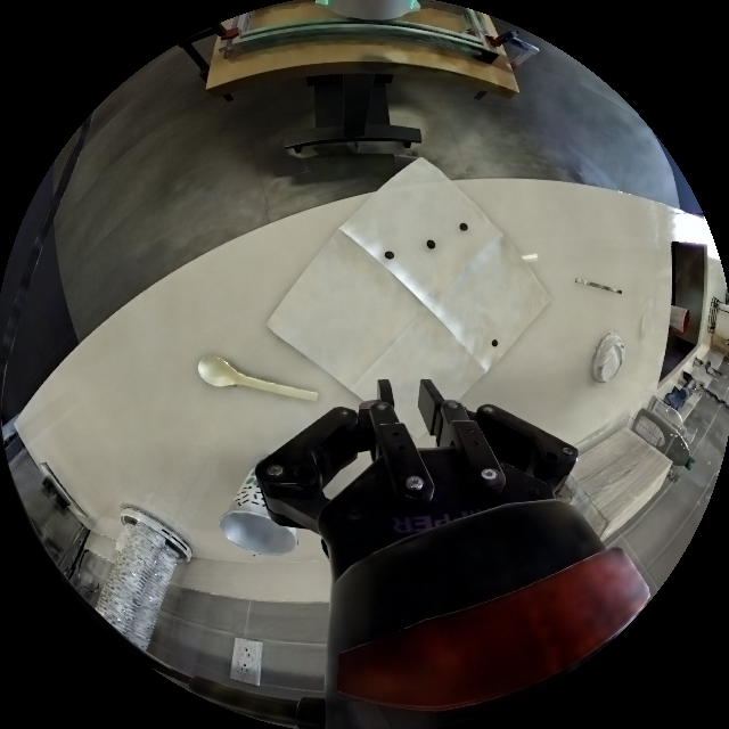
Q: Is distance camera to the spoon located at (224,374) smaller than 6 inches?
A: no
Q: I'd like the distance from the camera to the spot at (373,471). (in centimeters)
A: 8.4 centimeters
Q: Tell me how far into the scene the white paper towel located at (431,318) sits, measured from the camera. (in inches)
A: 10.1 inches
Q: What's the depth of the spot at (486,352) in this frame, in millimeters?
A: 280 millimeters
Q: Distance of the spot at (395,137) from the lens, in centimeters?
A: 73.0 centimeters
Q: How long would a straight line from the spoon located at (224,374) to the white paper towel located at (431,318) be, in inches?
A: 9.4 inches
